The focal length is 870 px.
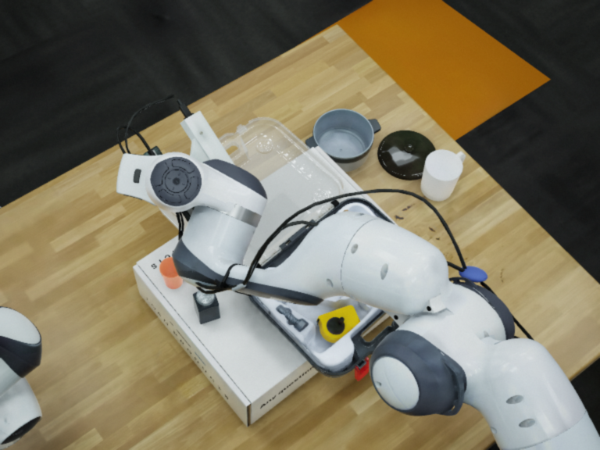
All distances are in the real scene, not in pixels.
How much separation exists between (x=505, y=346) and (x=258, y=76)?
3.425 ft

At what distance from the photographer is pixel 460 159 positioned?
169.8cm

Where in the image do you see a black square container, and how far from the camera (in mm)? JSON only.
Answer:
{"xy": [205, 317], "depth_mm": 1442}

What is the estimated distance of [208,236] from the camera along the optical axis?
124.1cm

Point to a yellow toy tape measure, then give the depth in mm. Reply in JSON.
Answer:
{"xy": [335, 326], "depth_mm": 1429}

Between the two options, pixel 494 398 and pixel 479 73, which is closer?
pixel 494 398

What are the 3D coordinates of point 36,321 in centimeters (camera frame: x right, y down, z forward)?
(-47.6, 17.4, 157.3)

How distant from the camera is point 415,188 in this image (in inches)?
69.18

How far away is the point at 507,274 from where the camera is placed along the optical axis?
1668 millimetres

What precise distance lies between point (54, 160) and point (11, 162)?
0.127m

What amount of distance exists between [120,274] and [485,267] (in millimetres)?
693

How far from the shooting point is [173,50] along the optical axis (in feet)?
9.405

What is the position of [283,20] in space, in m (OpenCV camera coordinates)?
(-0.054, -0.693, 2.956)

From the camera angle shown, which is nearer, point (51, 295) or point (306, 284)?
point (306, 284)

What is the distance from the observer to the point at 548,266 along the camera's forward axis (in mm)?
1681

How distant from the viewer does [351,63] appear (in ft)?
6.283

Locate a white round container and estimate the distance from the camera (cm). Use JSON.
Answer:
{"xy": [440, 175], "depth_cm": 167.7}

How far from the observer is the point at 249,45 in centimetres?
289.3

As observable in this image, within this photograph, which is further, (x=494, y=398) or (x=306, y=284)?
(x=306, y=284)

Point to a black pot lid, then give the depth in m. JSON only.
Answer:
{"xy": [405, 156], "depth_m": 1.777}

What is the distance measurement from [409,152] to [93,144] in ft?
4.058
